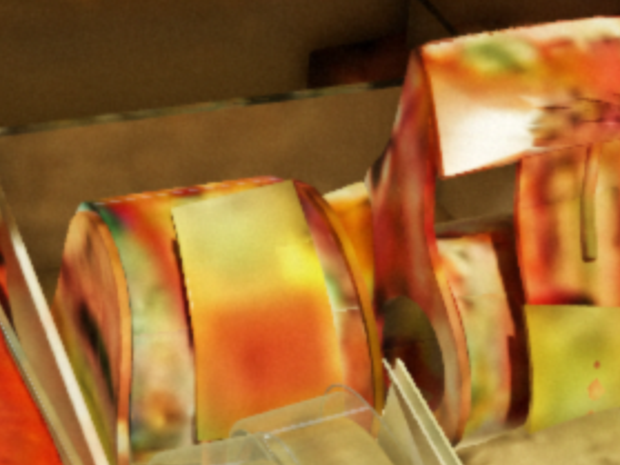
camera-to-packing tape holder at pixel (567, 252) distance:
25.5 centimeters.
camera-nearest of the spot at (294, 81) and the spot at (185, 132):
The spot at (185, 132).
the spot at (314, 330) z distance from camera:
24.5 centimeters.
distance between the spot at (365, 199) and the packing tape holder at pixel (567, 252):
6.0 centimeters.
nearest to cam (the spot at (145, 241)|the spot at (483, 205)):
The spot at (145, 241).
